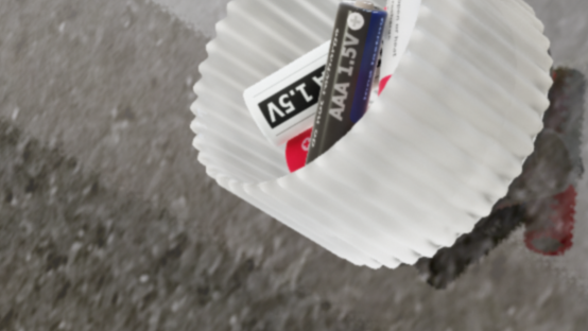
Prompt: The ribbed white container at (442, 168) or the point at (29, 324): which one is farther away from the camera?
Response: The point at (29, 324)

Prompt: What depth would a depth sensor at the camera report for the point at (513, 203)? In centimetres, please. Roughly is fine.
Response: 34 cm

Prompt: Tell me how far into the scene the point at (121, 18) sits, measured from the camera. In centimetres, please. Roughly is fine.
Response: 49 cm

